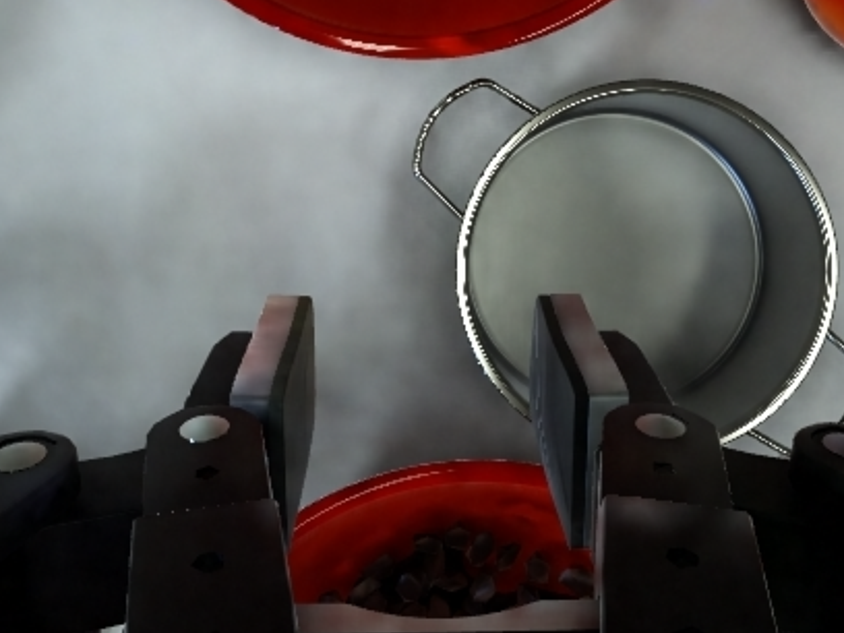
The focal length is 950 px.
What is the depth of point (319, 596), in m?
0.266
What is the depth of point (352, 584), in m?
0.270
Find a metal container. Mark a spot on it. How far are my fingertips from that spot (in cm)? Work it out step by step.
Where the fingertips would meet: at (420, 345), depth ≈ 15.0 cm
Metal container: at (605, 176), depth ≈ 27.7 cm
Ahead = object depth - fingertip depth = 27.7 - 15.0 = 12.7 cm
Right of the fingertips ≈ 5.7 cm
Down from the fingertips ≈ -3.1 cm
Straight-line distance = √(ahead² + right² + down²) = √(12.7² + 5.7² + (-3.1)²) = 14.3 cm
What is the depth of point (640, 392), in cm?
12.2
